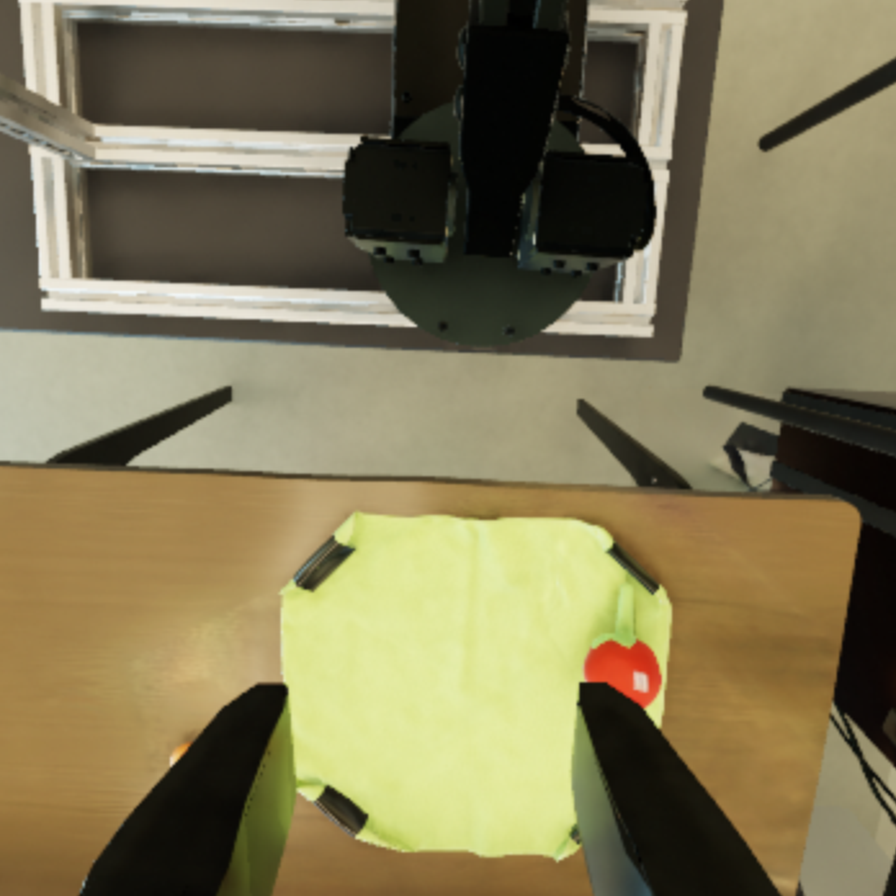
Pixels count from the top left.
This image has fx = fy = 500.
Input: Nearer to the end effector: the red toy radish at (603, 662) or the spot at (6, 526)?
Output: the red toy radish
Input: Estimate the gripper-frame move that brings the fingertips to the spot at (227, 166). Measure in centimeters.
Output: left 12.7 cm, up 17.2 cm, forward 23.4 cm
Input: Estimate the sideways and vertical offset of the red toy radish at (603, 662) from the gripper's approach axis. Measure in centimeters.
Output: right 11.3 cm, down 15.4 cm
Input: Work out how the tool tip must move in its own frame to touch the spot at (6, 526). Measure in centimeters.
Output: left 33.0 cm, down 7.4 cm, forward 27.3 cm
